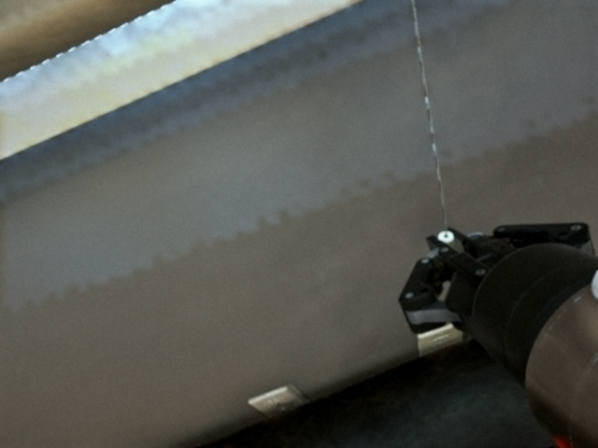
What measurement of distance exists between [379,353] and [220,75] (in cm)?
54.1

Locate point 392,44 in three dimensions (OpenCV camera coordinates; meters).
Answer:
(0.064, -0.123, 0.257)

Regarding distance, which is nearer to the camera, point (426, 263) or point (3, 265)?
point (426, 263)

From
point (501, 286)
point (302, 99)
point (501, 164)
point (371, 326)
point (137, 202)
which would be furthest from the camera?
point (371, 326)

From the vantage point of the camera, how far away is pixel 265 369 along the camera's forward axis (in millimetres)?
570

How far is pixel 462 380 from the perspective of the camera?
581 mm

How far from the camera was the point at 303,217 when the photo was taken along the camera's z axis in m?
0.355

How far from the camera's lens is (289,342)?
527 millimetres

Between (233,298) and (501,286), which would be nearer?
(501,286)

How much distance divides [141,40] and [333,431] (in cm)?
59.3

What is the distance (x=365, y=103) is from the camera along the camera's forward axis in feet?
0.933

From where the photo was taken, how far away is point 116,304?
0.378 m

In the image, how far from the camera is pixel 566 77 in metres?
0.316

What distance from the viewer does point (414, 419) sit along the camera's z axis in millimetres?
564

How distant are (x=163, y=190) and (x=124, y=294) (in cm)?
13.8

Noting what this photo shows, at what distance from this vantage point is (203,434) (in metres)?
0.703

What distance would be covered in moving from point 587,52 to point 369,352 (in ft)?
1.611

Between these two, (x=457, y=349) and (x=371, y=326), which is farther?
(x=457, y=349)

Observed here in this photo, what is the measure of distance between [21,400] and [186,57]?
0.487m

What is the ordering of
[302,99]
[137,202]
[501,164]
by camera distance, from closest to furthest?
1. [302,99]
2. [137,202]
3. [501,164]

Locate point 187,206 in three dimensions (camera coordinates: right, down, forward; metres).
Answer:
(-0.093, -0.014, 0.312)

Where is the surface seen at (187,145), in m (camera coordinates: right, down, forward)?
(-0.081, -0.057, 0.272)

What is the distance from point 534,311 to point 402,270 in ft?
1.007
